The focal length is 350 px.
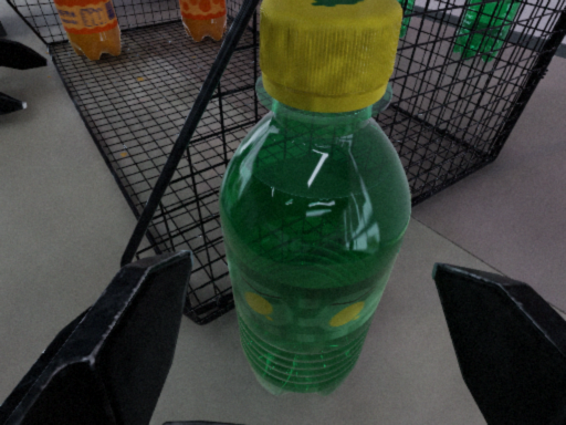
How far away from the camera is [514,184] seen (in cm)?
28.1

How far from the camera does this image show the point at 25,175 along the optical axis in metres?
0.284

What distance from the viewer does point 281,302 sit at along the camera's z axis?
3.98 inches

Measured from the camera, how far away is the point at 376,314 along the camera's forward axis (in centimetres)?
19.9

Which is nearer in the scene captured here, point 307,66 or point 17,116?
point 307,66

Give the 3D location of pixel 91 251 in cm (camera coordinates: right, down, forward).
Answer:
(-12.5, 2.6, 22.9)

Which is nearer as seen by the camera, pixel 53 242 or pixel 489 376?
pixel 489 376

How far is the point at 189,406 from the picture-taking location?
16.4 cm

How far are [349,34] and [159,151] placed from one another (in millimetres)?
275

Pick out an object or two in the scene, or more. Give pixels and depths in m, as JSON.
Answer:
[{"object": "black wire rack", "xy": [156, 197], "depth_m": 0.118}, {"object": "full orange soda bottle", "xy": [92, 32], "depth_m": 0.415}, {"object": "green soda bottle", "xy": [316, 232], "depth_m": 0.084}]

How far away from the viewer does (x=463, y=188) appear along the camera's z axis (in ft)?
0.907

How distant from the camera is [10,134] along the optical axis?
1.071 feet

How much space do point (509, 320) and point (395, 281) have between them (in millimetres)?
148

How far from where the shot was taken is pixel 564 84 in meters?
0.410

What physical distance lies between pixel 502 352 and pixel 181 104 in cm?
35.4

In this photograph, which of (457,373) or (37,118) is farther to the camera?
(37,118)

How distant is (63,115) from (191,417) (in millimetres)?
322

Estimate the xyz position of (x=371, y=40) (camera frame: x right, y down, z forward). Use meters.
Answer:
(0.016, -0.032, 0.065)
